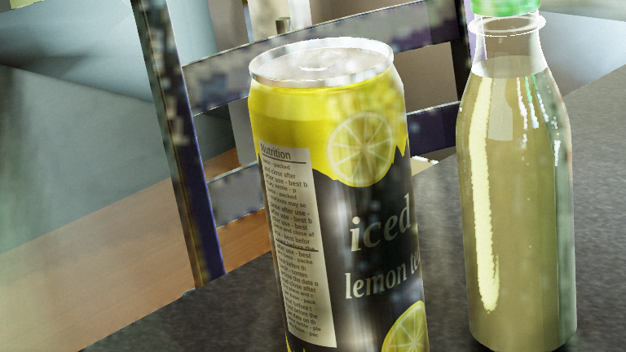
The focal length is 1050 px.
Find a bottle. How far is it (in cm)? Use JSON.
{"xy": [531, 128], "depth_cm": 41.8}
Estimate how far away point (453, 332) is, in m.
0.489
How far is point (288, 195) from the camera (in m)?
0.394
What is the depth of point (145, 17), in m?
1.020
